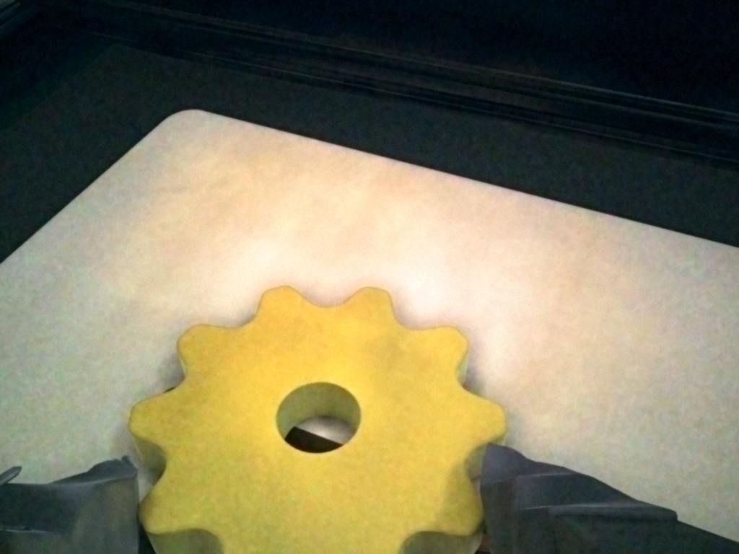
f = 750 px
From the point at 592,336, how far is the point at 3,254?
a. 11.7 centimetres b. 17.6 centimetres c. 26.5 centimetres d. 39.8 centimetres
c
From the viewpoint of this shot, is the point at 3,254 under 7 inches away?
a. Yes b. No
b
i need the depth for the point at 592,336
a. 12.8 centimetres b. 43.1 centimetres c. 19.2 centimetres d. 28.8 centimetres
a
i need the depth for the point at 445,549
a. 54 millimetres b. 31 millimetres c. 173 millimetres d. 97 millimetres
d
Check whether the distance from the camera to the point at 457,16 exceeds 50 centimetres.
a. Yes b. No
b
